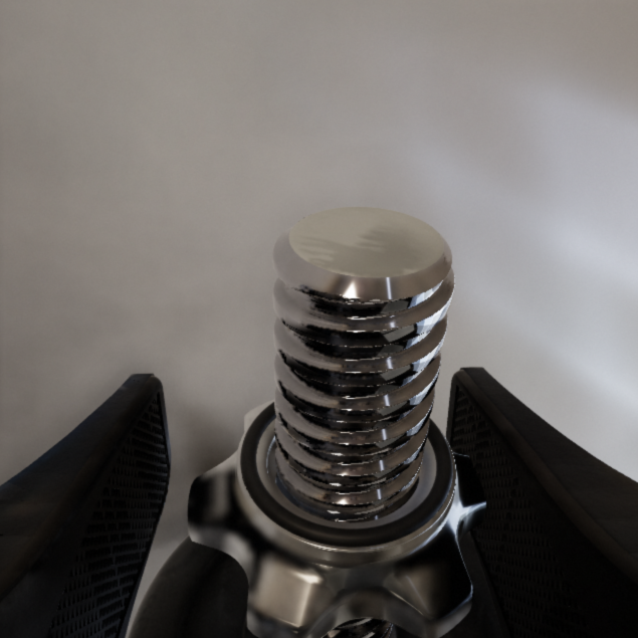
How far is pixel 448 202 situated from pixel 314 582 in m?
0.096

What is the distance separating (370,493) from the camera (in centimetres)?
9.1

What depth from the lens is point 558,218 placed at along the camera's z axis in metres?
0.174

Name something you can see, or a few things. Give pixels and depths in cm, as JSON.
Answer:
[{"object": "silver nut", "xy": [344, 582], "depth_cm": 8.8}, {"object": "silver dumbbell bar", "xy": [379, 371], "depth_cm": 7.6}]

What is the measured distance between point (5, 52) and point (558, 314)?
173 mm

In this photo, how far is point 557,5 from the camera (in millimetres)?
134

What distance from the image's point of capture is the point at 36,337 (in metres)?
0.113

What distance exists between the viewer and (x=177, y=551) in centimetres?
14.8

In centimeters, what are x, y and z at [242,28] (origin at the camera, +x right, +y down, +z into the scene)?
(-1.3, -4.9, 10.3)

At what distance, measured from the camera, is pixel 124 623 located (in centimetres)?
9.6

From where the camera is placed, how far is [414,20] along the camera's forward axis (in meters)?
0.118

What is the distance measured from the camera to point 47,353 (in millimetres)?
116

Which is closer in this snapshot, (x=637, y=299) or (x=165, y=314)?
(x=165, y=314)

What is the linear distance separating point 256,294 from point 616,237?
0.417ft

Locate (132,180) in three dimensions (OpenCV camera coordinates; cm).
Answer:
(-3.3, -2.5, 10.7)

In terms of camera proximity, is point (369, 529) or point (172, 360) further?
point (172, 360)

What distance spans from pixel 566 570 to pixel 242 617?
0.087 m
